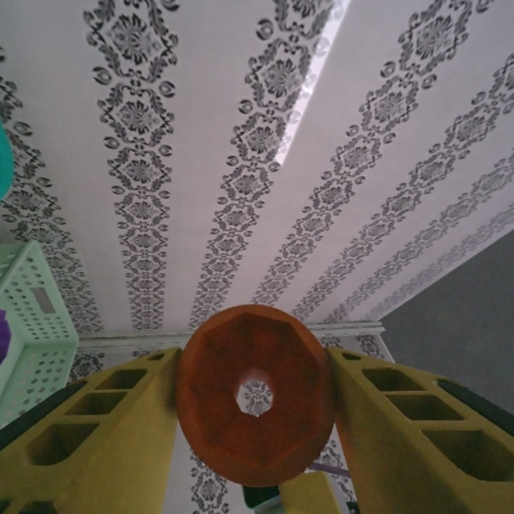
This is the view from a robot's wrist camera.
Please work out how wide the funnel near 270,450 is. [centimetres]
That'd be about 5.3 cm.
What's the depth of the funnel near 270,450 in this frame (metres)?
It's 0.078 m away.
